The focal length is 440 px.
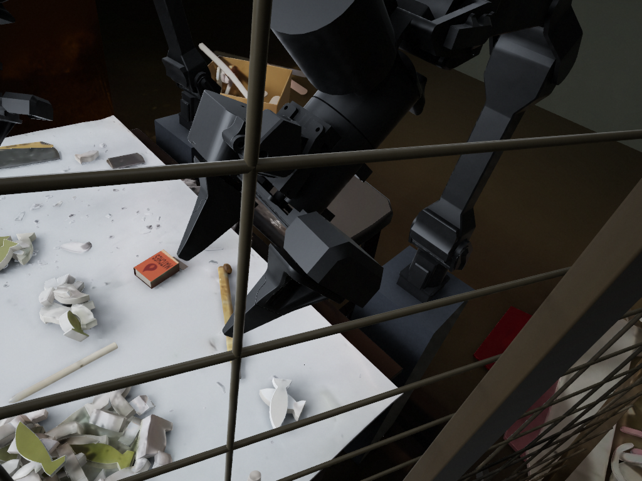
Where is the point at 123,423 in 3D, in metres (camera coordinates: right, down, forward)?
(-0.217, 0.202, 0.483)

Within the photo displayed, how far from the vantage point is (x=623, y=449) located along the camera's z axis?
44.27 inches

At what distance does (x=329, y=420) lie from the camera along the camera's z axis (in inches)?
21.25

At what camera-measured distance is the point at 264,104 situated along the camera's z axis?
1314 mm

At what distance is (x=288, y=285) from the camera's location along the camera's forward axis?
27.8 cm

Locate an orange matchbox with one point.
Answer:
[164, 260]

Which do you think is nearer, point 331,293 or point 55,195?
point 331,293

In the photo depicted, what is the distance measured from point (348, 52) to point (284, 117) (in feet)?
0.158

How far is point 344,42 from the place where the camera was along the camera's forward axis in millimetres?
215

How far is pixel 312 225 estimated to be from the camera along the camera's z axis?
246 millimetres

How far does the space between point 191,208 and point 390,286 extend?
377 mm

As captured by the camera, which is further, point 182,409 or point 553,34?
point 182,409

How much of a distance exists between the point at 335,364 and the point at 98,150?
63.5 cm

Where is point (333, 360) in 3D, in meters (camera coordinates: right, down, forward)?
(0.017, 0.165, 0.604)

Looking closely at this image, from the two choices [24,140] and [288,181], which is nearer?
[288,181]

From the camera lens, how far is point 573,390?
3.999 ft

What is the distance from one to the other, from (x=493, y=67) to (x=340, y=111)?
30.7 centimetres

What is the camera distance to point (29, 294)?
0.600 m
